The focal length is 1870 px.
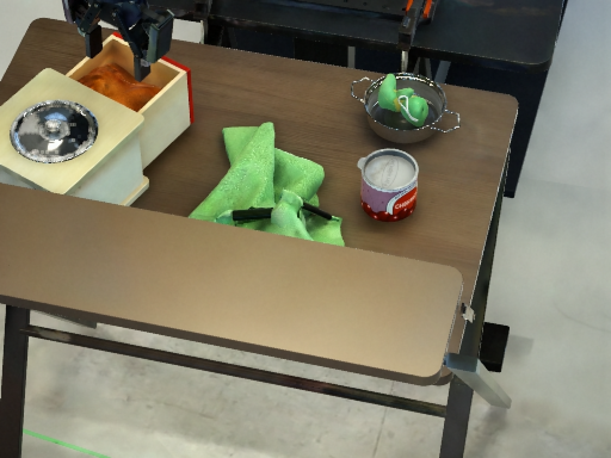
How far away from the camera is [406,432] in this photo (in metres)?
2.819

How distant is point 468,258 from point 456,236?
0.035 m

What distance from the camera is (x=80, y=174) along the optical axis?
6.721 ft

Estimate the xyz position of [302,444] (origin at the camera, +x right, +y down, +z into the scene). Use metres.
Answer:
(-0.004, 0.324, 2.806)

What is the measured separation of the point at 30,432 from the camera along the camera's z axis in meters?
2.826

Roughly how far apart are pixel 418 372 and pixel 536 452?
0.993 meters

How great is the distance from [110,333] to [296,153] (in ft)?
2.726

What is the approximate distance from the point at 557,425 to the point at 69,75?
104.0 cm

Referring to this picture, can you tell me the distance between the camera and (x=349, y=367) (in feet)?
6.103

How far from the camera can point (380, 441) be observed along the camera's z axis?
2808 mm

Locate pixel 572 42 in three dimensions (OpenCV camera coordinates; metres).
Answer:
(0.486, -0.341, 3.403)

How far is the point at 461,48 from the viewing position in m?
2.335

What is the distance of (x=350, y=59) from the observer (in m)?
2.506

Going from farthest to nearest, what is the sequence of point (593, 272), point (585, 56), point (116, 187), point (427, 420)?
point (585, 56) > point (593, 272) > point (427, 420) > point (116, 187)

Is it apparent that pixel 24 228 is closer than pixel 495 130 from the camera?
Yes

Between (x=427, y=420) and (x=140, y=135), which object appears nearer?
(x=140, y=135)

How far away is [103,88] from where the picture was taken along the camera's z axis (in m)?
2.183
